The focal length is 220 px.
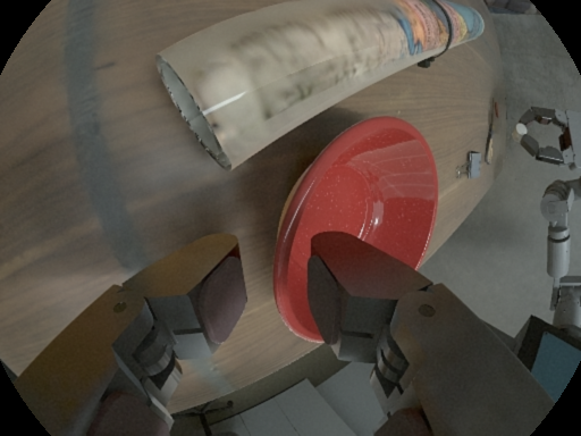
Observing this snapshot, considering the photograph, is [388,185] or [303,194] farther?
[388,185]

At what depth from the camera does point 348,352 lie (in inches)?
2.65

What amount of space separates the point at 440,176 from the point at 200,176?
315mm

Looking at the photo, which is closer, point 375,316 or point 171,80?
point 375,316

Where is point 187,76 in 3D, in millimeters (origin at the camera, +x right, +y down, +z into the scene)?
(-31, -43, 53)

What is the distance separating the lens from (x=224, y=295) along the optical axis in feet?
0.253

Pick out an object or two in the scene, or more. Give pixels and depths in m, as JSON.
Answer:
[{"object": "rolled map", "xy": [246, 101], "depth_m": 0.065}, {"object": "clip", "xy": [477, 161], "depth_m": 0.319}]

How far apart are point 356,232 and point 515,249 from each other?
123.1 cm

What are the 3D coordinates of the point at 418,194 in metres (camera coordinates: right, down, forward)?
(0.111, -0.020, 0.171)

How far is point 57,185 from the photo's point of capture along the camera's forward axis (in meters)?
0.073

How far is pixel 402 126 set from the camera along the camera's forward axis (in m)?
0.112

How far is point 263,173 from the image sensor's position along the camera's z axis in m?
0.138

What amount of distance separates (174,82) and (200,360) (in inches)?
8.01

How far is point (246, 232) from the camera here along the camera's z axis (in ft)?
0.474

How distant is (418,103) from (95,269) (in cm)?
32.5

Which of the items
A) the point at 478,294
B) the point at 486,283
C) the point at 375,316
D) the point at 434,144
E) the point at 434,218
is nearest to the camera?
the point at 375,316

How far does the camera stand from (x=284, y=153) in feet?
0.463

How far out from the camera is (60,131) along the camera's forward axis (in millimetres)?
66
